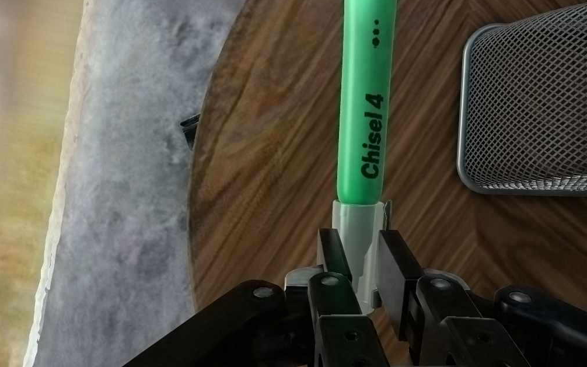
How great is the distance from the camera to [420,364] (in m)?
0.120

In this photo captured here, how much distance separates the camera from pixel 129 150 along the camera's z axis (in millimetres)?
754

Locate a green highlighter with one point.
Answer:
(363, 75)

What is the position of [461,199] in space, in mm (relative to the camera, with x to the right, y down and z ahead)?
(102, 10, 290)

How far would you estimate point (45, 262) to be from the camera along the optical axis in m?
0.827

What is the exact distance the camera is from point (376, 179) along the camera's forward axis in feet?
0.538

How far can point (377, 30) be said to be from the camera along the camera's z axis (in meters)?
0.158

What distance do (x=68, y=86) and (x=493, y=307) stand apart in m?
1.278

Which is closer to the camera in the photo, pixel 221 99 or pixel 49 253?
pixel 221 99

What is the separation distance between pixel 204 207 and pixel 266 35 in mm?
110

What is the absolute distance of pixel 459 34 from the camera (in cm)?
28.5

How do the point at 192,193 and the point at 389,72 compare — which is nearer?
the point at 389,72

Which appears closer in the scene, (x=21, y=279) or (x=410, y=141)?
(x=410, y=141)

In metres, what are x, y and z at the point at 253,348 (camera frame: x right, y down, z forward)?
(-0.011, 0.043, 0.120)

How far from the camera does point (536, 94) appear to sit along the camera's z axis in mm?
219

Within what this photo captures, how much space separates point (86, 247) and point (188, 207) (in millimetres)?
569

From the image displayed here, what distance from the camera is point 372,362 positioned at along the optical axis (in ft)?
0.286

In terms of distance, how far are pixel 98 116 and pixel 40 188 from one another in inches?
22.57
